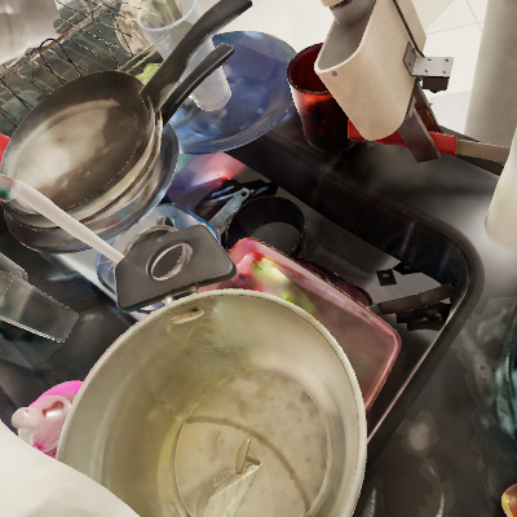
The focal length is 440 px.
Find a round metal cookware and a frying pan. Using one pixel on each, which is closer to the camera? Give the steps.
Round metal cookware: pixel (251, 433), depth: about 31.8 cm
Frying pan: pixel (89, 118), depth: about 55.4 cm
Depths: 31.8 < 55.4
Answer: round metal cookware
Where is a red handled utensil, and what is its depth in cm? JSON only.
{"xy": [480, 149], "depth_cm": 47.9}
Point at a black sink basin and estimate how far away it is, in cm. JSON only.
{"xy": [418, 241], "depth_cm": 54.1}
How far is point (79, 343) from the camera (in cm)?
51.0
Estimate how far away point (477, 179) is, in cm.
52.7
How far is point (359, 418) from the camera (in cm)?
23.0
